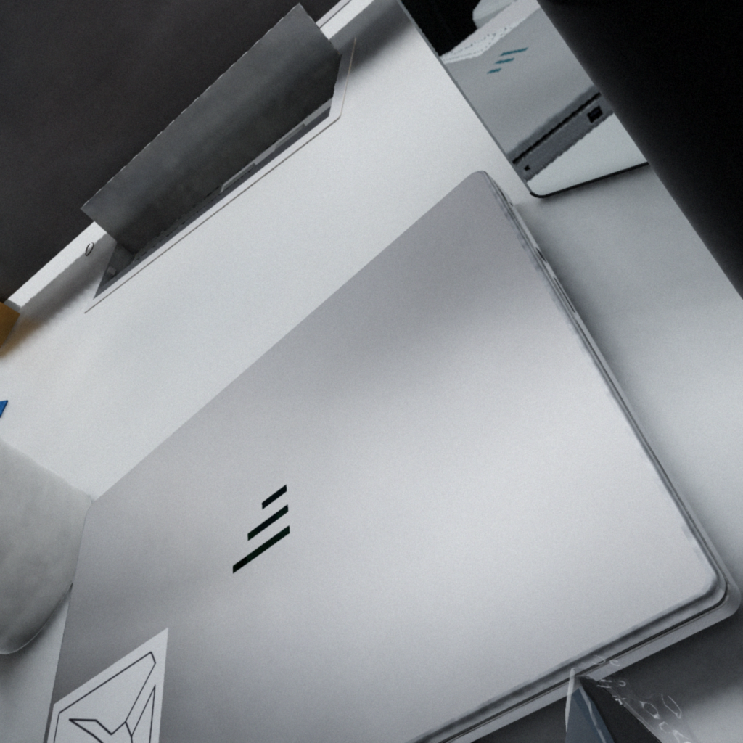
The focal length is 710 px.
Query: Does the ray from the fingers go within 40 millimetres of the laptop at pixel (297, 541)?
Result: no
Query: how far from the spot at pixel (428, 312) are the gripper tips right now
Write numbers in words.
Result: two hundred twenty-one millimetres
Query: Could you tell me the side and height adjustment to line the gripper up with the spot at pixel (698, 291)? Write numbers in words.
Result: right: one hundred thirty-five millimetres, up: eighteen millimetres
Query: Robot, how far are your fingertips from the spot at pixel (503, 722)? Write numbers in words.
Result: one hundred twenty-six millimetres
Query: Teleop check — nudging the hand 100 millimetres forward, would it still be short of the laptop?
Result: yes
Query: remaining end effector advance to the spot at pixel (698, 291)? Write numbers in words.
Result: one hundred fifty-seven millimetres
